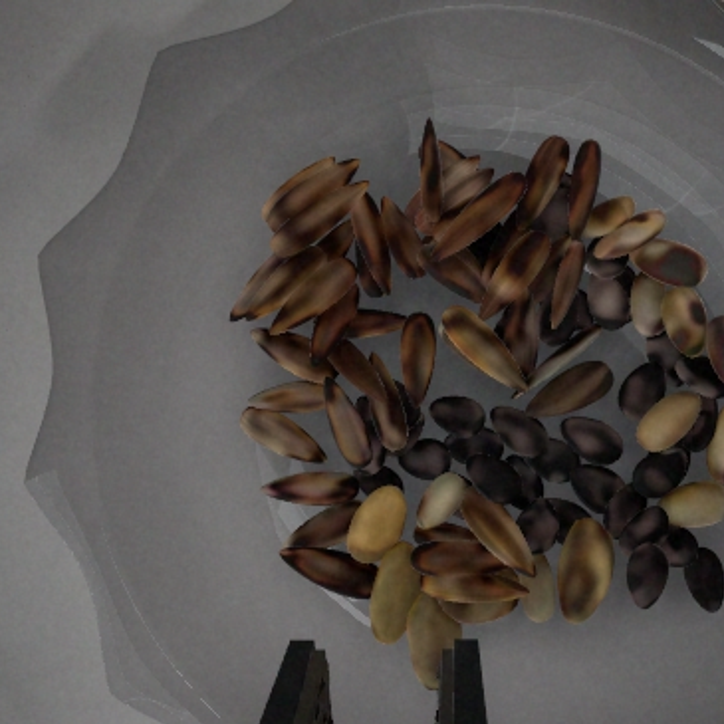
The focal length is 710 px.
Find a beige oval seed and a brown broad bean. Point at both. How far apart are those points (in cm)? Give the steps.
Beige oval seed: at (649, 312), depth ≈ 15.9 cm
Brown broad bean: at (588, 568), depth ≈ 16.4 cm
Difference in the image plane ≈ 6.0 cm
Depth difference = 16.4 − 15.9 = 0.5 cm
Distance = √(difference in the image plane² + depth difference²) = √(6.0² + 0.5²) = 6.0 cm
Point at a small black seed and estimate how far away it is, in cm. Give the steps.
Location: (703, 576)
Opposite edges: (698, 547), (711, 612)
Apparent size = √((711 − 698)² + (612 − 547)²) = 66 px
Physical size ≈ 1.4 cm
Distance = focal length × physical size ÷ apparent size = 710 × 1.4 ÷ 66 = 15.1 cm
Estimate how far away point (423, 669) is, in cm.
16.7
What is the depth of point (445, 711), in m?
0.109
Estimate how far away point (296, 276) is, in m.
0.169
